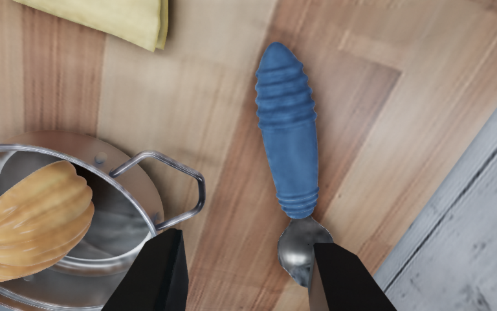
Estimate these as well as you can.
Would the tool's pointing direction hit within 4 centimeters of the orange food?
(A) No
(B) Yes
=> A
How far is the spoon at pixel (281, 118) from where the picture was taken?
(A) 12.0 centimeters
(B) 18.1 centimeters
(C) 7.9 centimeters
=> A
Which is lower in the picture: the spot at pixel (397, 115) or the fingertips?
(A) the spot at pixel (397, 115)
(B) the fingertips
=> B
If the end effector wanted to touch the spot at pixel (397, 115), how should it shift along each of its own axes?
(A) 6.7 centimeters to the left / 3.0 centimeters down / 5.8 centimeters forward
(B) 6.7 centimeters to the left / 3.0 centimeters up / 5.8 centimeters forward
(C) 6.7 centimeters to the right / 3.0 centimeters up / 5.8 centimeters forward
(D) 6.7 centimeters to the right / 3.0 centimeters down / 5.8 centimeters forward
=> C
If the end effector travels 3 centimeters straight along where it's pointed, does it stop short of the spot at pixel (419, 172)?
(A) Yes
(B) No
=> A
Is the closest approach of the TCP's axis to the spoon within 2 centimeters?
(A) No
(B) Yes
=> A
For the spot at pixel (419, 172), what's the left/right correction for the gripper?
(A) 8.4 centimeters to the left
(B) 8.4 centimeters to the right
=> B
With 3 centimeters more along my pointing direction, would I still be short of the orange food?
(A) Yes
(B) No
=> B
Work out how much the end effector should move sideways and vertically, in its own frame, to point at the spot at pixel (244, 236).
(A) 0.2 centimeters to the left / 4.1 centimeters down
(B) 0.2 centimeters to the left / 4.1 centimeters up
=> A
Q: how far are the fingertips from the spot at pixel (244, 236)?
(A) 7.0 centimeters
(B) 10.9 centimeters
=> A
